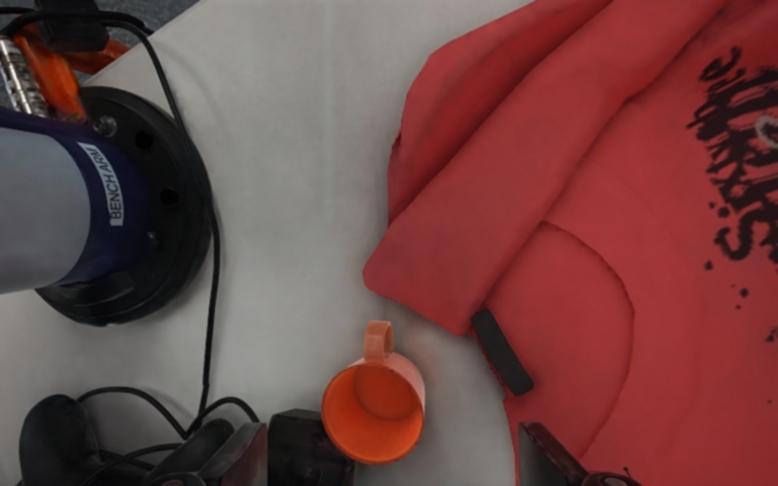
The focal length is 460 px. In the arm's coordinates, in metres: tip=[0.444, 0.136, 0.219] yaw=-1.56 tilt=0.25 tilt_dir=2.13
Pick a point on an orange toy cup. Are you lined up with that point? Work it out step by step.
Orange toy cup: at (377, 416)
Spot straight below the gripper: (438, 324)
Error right in the image ≈ -0.039 m
Error up in the image ≈ -0.062 m
Image right, in the arm's axes = (cos(yaw), sin(yaw)) = (cos(-1.56), sin(-1.56)) = (0.011, -1.000)
Image up, in the arm's axes = (-sin(yaw), cos(yaw)) = (1.000, 0.011)
Move = error right × image right + error up × image up = -0.039 × (0.011, -1.000) + (-0.062) × (1.000, 0.011) = (-0.062, 0.038) m
Target = tip + move = (0.444, 0.136) + (-0.062, 0.038) = (0.382, 0.174) m
Length of the move = √((-0.062)² + 0.038²) = 0.073 m
Lined up (within 0.02 m)? 0.073 ≥ 0.02, so no
